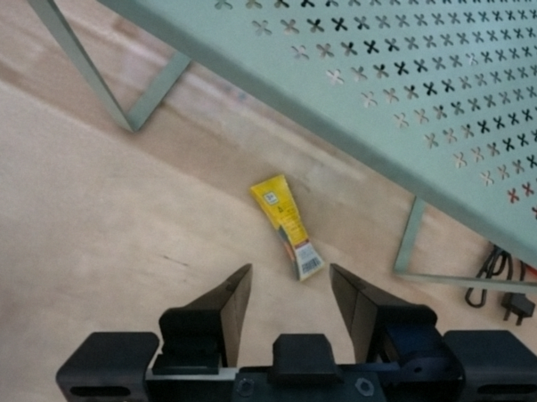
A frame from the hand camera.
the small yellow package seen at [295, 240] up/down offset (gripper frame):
4 mm up
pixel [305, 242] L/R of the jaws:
right
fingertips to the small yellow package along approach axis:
35 mm
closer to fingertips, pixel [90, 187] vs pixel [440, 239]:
pixel [90, 187]
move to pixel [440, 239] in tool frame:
184 mm right, 32 mm down, 100 mm forward
